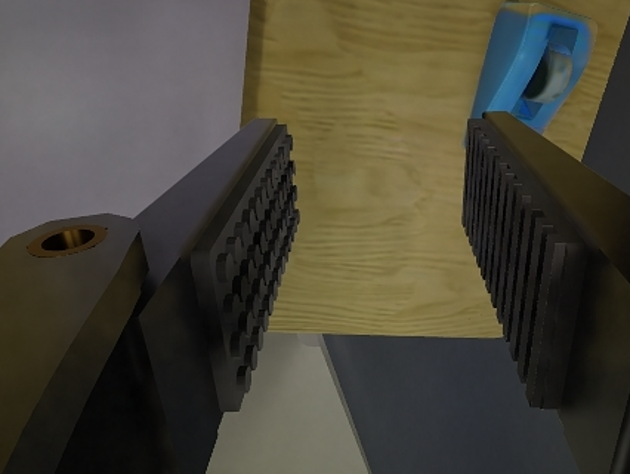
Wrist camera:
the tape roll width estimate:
2.1cm
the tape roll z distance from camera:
33.2cm
